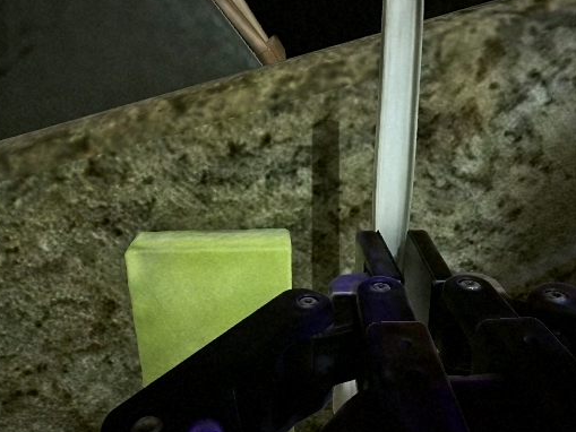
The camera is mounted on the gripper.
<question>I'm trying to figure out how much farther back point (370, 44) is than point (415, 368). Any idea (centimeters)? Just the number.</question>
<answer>12.1</answer>
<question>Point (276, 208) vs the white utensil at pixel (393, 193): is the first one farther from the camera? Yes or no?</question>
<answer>yes</answer>
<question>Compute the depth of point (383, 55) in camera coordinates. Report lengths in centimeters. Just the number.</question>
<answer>14.3</answer>
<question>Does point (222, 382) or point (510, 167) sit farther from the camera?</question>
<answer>point (510, 167)</answer>
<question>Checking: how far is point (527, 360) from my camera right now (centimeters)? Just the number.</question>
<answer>9.0</answer>
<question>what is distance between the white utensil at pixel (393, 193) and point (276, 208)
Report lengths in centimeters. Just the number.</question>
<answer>7.6</answer>
